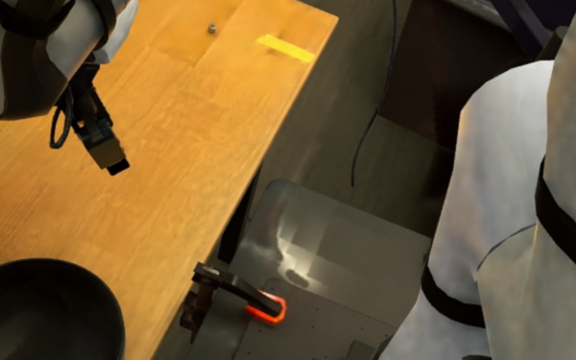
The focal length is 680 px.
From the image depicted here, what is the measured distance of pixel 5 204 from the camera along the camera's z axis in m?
0.78

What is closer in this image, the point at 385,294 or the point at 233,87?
the point at 385,294

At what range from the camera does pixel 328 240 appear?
793mm

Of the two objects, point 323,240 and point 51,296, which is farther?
point 323,240

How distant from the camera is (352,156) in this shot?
191.4 centimetres

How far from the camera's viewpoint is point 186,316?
78.3 cm

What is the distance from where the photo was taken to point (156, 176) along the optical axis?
84.0 centimetres

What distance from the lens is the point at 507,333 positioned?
30.9cm

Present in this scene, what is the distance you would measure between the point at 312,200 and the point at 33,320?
34.0 cm

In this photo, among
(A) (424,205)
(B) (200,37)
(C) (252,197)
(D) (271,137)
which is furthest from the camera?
(A) (424,205)

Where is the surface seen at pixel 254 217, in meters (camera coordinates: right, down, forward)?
(-0.039, 0.044, 0.792)

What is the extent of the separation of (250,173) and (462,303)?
49.5 centimetres

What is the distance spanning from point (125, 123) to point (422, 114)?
123.3 cm

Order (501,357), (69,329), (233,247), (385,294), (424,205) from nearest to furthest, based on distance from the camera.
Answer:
(501,357)
(69,329)
(385,294)
(233,247)
(424,205)

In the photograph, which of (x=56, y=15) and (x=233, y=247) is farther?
(x=233, y=247)

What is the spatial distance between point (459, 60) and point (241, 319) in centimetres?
123.6

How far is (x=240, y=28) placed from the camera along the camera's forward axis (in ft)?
3.39

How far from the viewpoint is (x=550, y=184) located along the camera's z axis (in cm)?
26.4

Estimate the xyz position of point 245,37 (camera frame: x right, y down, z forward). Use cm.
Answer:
(-6.5, -21.5, 102.1)

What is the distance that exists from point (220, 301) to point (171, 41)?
436mm

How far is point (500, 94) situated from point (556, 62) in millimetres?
116

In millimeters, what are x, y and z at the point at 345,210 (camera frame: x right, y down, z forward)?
(70, 37, 824)

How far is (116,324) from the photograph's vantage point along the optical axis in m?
0.66
